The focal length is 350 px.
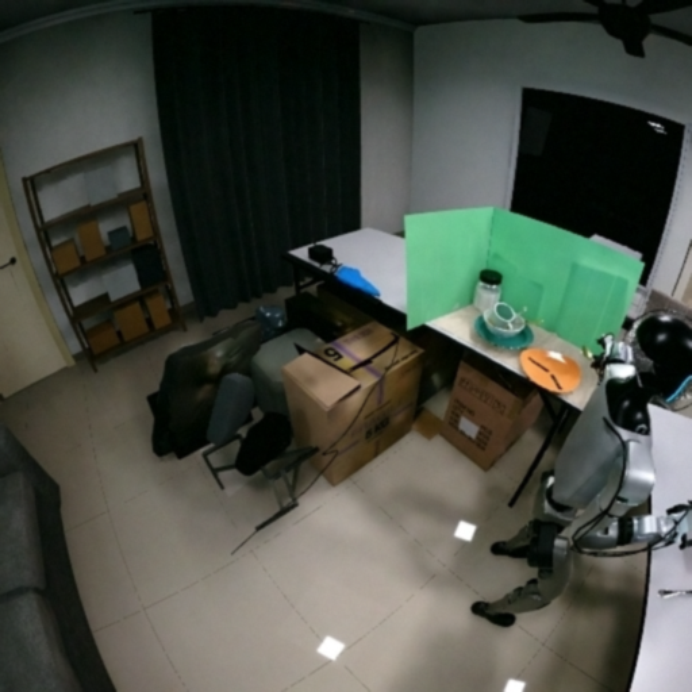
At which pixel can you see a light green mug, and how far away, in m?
(500, 312), 1.263 m

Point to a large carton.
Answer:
(337, 385)

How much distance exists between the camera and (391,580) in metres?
1.192

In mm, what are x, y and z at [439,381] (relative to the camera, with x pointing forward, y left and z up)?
(2023, -567, -216)

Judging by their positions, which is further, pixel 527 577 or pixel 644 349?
pixel 527 577

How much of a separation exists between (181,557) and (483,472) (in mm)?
1526

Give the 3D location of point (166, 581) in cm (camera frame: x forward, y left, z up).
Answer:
(113.0, 79.0, -104.1)

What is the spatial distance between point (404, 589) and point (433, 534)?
29.3cm

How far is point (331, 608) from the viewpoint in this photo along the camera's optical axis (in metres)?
1.097

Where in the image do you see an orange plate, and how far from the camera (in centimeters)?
(546,373), 107.9 centimeters

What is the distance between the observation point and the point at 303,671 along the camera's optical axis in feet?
2.878

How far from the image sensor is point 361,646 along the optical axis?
96.3 centimetres

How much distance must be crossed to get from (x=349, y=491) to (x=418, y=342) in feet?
2.590

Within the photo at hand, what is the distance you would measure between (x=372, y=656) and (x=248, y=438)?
102.2 cm

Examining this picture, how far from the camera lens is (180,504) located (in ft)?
4.791

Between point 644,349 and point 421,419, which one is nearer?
point 644,349

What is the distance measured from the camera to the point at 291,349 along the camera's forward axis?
1706 millimetres

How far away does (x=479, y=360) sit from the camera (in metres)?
1.465

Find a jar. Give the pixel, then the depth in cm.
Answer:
[481, 302], 138.7 cm

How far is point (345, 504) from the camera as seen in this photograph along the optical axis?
149.9 cm

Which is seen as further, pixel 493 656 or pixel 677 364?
pixel 493 656
